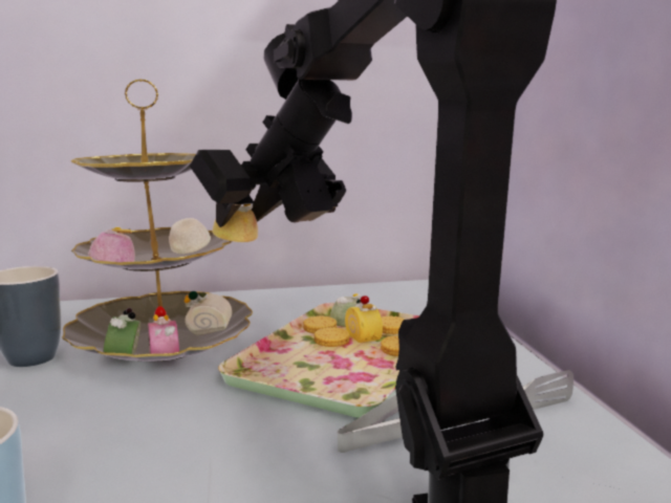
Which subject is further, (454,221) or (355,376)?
(355,376)

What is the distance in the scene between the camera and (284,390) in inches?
27.14

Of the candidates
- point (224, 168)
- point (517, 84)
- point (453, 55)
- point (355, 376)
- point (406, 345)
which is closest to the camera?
point (453, 55)

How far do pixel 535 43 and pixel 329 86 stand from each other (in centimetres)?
29.0

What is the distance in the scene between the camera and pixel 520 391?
17.78 inches

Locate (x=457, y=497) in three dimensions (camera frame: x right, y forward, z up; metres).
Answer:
(0.085, 0.432, -0.171)

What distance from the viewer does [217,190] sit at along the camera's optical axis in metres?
0.638

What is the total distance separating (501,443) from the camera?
16.69 inches

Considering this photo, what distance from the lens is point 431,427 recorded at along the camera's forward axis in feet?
1.369

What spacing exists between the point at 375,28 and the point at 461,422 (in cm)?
32.7

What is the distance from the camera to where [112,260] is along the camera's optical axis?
0.776m

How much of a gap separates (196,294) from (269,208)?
19.0 centimetres

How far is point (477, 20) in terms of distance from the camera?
0.361 meters

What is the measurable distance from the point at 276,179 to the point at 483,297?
31.9cm

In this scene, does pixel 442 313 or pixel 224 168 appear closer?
pixel 442 313

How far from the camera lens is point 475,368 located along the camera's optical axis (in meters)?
0.430

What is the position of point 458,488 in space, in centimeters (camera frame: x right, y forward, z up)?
(8.5, 43.0, -16.5)
